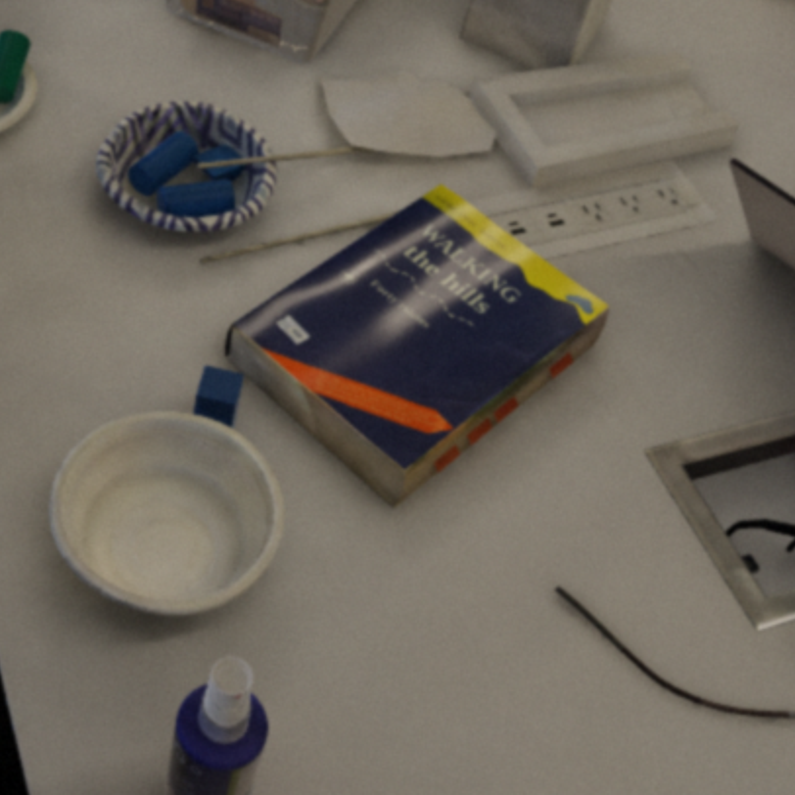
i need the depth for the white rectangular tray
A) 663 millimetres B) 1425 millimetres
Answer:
B)
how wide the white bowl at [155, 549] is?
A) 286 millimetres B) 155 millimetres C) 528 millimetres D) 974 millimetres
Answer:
B)
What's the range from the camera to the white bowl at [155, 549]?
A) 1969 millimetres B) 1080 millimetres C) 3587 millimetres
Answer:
B)
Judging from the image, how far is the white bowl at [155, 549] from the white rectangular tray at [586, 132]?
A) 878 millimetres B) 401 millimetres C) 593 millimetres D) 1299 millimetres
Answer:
C)
